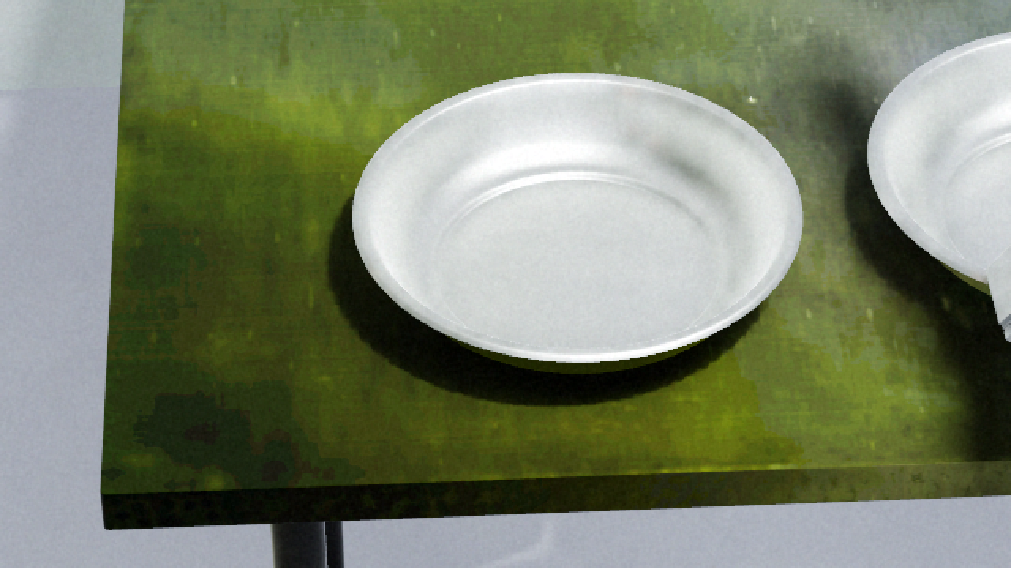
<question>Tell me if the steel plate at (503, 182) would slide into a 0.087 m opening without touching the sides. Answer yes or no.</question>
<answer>No</answer>
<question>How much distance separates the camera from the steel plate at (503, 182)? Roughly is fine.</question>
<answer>Approximately 1.4 m</answer>
